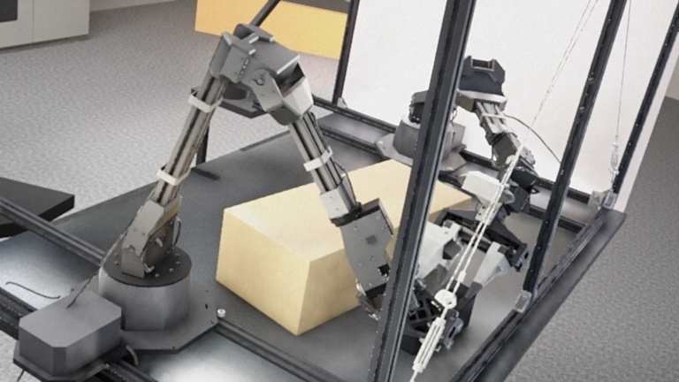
* **range to the spot at pixel (357,152):** 191 centimeters
* **camera-nearest of the spot at pixel (581,339) and the spot at pixel (286,351):** the spot at pixel (286,351)
* **depth at the spot at pixel (64,199):** 159 centimeters
* **distance camera to the spot at pixel (316,357):** 117 centimeters
* **depth to the spot at pixel (327,299):** 123 centimeters
* **the spot at pixel (219,351) depth (from camera):** 114 centimeters
* **3D distance between the spot at pixel (219,351) and the spot at pixel (286,351):** 9 centimeters
* **3D distance between the spot at pixel (64,199) and the spot at pixel (316,357):** 70 centimeters
